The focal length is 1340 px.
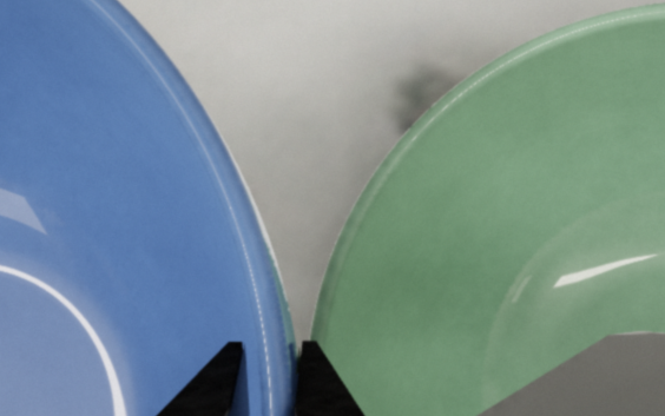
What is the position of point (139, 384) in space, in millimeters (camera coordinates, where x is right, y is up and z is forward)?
(-28, -26, 194)

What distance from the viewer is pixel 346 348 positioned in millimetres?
237

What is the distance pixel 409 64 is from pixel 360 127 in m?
0.02

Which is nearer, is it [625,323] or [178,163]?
[178,163]

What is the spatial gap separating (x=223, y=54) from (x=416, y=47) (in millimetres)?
44

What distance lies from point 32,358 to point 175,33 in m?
0.12

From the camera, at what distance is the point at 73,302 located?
19.9 cm

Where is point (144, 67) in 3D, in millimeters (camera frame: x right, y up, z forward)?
(-20, 15, 141)

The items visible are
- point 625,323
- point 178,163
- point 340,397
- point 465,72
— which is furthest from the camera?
point 465,72

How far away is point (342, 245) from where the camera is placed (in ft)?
0.75

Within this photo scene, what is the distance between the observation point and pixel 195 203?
0.572ft

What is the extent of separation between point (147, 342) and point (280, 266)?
0.10 metres

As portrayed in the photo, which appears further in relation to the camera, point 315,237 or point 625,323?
point 315,237

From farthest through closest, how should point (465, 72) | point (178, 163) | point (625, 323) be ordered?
point (465, 72)
point (625, 323)
point (178, 163)

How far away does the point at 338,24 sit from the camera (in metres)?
0.30

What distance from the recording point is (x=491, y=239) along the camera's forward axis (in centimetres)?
26.5

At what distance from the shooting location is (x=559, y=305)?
0.27m

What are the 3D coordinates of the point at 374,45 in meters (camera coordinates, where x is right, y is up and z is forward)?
(0.009, 0.036, 0.297)

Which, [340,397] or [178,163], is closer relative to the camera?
[340,397]

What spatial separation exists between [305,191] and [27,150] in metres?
0.11

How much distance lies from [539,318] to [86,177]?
115 mm

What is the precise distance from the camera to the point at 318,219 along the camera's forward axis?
295 mm

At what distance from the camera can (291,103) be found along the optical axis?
0.983 feet
